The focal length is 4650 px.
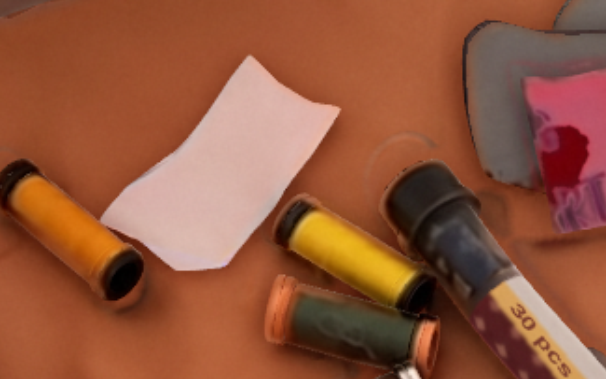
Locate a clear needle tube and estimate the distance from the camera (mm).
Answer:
(457, 228), 1640 mm

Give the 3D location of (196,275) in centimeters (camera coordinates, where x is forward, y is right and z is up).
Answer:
(166.0, -3.8, -3.1)

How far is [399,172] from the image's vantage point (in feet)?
5.421

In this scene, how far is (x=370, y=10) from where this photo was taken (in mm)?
1716

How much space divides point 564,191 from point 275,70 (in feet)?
0.400

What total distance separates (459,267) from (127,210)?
12.4 centimetres

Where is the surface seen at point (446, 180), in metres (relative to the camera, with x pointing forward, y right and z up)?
(1.649, 0.051, 0.003)

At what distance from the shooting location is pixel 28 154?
1686 mm

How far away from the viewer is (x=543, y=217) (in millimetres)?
1671

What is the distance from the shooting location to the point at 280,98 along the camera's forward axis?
1.690m

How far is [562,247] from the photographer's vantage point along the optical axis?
1665 millimetres

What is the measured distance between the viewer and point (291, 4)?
5.636 feet

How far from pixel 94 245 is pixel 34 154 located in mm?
57

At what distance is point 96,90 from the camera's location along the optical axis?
1700 millimetres
